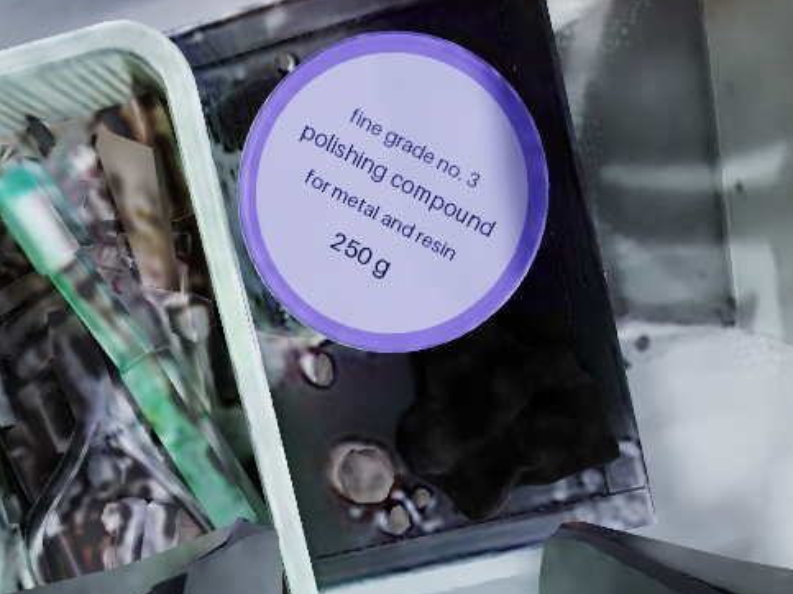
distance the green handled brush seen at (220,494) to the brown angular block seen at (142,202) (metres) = 0.11
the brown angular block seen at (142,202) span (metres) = 0.06
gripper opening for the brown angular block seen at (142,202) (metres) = 0.02
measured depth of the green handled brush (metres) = 0.34
